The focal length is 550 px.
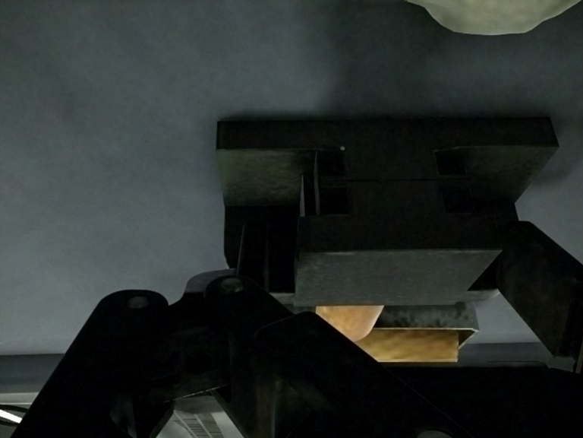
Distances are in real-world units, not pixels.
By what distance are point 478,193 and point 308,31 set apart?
8.5 centimetres

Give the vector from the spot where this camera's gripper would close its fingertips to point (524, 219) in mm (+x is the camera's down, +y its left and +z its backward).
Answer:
(-8, -67, -55)

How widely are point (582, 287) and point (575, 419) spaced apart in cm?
5.2

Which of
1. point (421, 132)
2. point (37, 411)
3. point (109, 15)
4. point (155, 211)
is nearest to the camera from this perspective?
point (37, 411)

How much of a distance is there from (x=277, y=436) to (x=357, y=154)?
0.086 metres

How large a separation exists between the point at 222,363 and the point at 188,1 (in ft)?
0.268

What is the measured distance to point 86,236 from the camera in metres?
0.231

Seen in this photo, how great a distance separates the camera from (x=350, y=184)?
0.155 metres

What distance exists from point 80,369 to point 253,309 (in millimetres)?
33

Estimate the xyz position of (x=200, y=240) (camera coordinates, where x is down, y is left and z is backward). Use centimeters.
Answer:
(0.9, 3.9, -23.7)

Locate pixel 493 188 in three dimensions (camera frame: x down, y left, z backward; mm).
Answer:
(-10, -66, -184)

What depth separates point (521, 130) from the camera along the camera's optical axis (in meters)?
0.165

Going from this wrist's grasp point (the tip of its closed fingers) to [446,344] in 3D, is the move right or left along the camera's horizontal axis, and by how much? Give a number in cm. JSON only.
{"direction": "right", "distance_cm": 5.0}

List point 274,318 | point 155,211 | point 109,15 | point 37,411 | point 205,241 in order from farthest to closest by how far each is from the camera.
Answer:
1. point 205,241
2. point 155,211
3. point 109,15
4. point 274,318
5. point 37,411

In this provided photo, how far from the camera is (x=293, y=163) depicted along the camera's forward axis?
0.166m

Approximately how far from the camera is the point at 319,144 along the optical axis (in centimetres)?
16.1

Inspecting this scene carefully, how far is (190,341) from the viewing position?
0.111m

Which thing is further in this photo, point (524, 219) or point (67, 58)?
point (524, 219)

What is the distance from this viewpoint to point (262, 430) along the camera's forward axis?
0.335 ft

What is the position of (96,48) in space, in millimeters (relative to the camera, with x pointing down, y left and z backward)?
(-43, 49, -138)

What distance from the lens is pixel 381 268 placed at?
156 millimetres

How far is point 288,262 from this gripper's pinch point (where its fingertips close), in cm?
2.9

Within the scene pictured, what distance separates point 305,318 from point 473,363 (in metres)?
0.030

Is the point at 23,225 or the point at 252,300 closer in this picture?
the point at 252,300

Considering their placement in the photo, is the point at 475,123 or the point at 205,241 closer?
the point at 475,123

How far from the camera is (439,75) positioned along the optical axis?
15.1 cm

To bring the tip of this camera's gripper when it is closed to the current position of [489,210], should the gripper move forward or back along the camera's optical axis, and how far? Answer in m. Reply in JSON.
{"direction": "forward", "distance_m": 0.020}
